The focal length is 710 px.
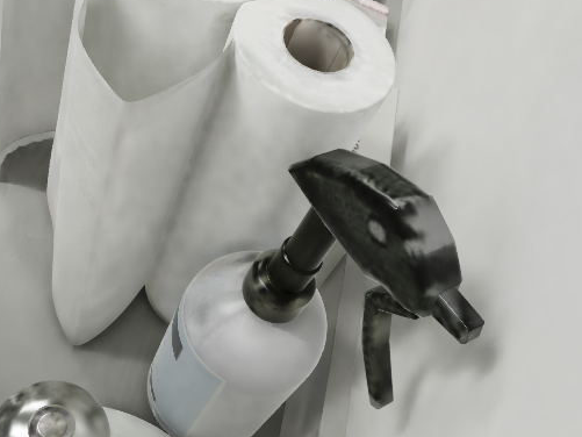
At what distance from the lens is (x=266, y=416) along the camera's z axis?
0.484 metres

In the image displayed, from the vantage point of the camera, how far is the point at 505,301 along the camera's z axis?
0.321m

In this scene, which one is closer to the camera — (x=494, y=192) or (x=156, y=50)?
(x=494, y=192)

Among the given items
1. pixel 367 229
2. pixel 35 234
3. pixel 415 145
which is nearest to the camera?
pixel 367 229

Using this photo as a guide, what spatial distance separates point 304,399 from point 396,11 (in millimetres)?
424

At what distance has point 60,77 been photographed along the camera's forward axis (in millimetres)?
574

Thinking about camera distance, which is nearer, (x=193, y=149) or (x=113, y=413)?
(x=193, y=149)

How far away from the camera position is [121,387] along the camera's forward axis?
532 mm

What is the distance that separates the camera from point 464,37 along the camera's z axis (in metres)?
0.512

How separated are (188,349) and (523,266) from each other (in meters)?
0.208

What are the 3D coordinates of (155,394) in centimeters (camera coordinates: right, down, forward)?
(-9.7, 12.5, 50.8)

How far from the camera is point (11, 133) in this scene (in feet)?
1.957

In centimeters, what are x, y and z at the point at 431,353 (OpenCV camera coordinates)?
(7.5, 7.2, 37.9)

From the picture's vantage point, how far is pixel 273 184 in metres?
0.407

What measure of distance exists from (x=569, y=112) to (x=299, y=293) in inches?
6.72

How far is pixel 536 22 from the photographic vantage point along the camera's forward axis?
1.299 ft

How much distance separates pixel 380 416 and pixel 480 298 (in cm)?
11.2

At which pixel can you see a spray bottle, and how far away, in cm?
(208, 378), 42.8 cm
